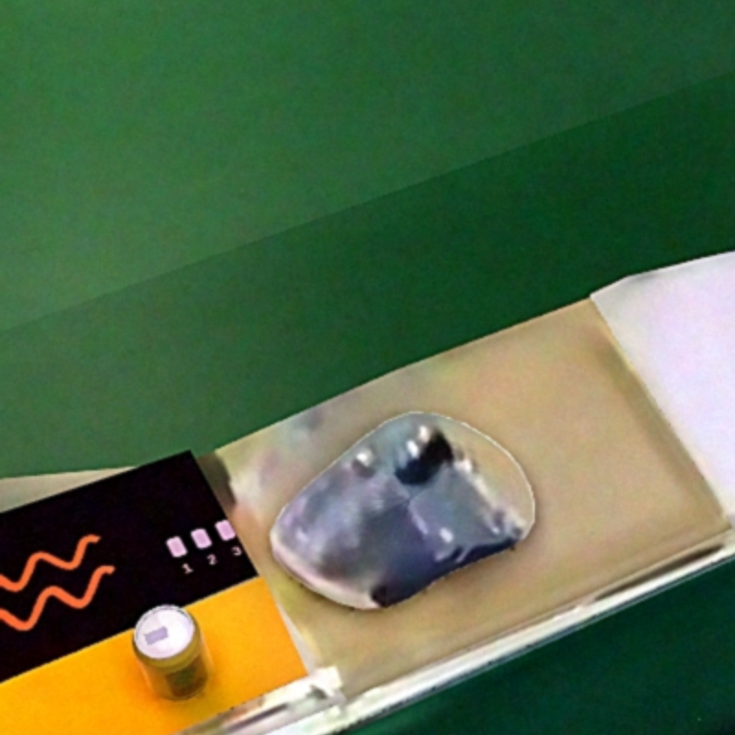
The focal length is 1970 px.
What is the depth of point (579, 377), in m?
2.217
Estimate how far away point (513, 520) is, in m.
2.070
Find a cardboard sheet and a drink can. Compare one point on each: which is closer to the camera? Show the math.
Cardboard sheet: at (614, 441), depth ~ 216.5 cm
Drink can: at (173, 669), depth ~ 191.9 cm
Depths: 191.9 < 216.5
Closer: drink can
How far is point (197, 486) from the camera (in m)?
2.132
